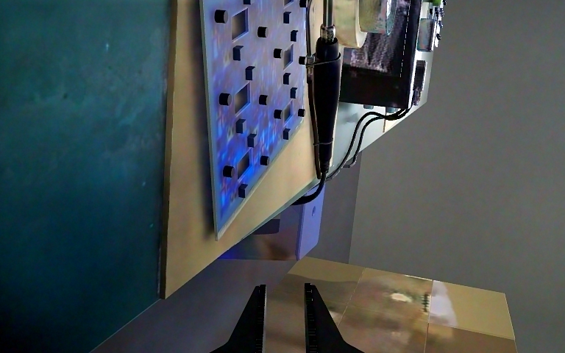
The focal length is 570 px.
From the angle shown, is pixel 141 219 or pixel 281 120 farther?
pixel 281 120

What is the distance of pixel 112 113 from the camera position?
0.674 ft

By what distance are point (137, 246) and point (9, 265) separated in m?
0.07

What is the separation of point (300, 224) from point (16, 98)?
1.36 m

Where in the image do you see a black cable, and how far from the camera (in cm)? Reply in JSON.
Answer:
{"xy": [324, 173], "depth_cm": 52.2}

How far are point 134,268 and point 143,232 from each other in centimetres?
1.5

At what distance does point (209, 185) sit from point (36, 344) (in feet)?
0.42

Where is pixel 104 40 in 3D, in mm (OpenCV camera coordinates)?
(-61, -46, 195)

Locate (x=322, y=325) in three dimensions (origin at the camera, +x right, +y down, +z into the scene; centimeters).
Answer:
(1.0, 3.7, 14.0)

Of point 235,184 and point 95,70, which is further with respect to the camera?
point 235,184

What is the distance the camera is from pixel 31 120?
6.55 inches

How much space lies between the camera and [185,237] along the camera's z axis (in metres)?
0.27

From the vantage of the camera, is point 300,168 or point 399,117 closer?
point 300,168

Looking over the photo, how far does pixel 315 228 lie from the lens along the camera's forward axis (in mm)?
1686

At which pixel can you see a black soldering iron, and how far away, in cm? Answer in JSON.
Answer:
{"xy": [329, 70], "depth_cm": 44.7}

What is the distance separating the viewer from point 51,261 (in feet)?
0.61

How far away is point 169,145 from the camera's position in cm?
24.6

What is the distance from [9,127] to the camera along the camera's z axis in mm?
158

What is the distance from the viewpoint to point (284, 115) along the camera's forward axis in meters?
0.41
